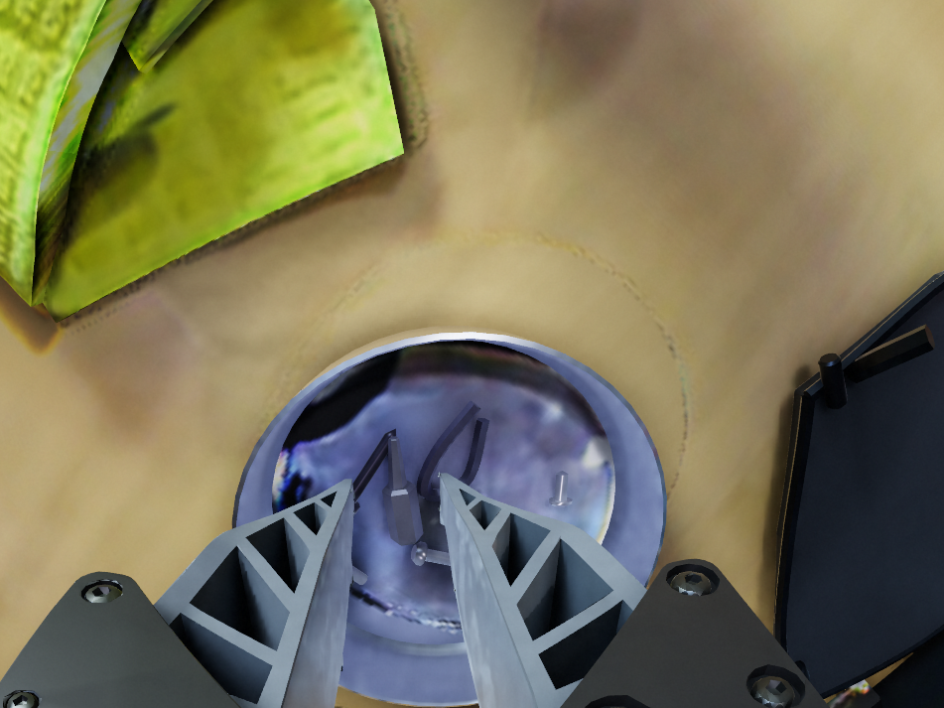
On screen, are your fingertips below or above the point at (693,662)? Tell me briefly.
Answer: In the photo, the fingertips are above the point at (693,662).
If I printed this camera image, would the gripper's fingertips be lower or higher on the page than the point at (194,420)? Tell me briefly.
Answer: In the camera image, the gripper's fingertips appear lower than the point at (194,420).
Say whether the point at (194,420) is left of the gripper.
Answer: yes
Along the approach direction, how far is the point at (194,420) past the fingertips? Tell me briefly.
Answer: Approximately 0.012 m.
